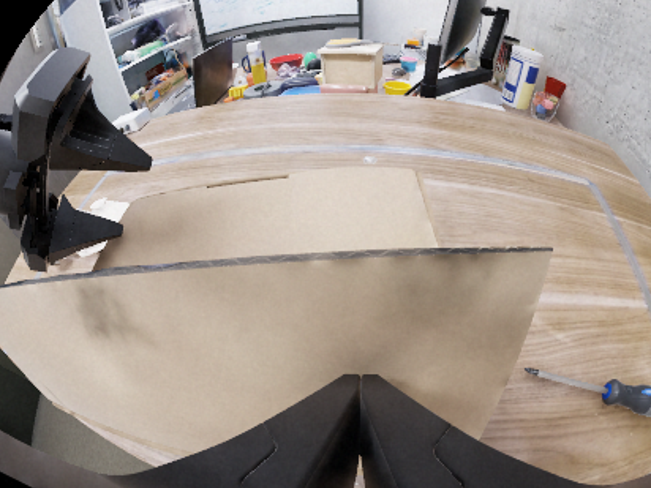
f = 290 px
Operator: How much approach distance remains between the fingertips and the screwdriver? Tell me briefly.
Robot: Still 93 millimetres.
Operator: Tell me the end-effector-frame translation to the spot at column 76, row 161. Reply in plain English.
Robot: 157 millimetres left, 90 millimetres up and 29 millimetres forward in the hand's frame.
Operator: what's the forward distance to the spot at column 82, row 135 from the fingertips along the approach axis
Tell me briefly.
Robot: 34 millimetres ahead.
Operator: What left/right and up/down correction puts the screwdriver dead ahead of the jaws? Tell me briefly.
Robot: About 286 millimetres right and 107 millimetres down.
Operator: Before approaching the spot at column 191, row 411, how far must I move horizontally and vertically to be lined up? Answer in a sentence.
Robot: Adjust 59 millimetres left and 18 millimetres down.
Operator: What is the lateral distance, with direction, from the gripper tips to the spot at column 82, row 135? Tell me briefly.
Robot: Just about 164 millimetres left.
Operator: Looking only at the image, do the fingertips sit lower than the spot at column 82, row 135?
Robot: Yes.
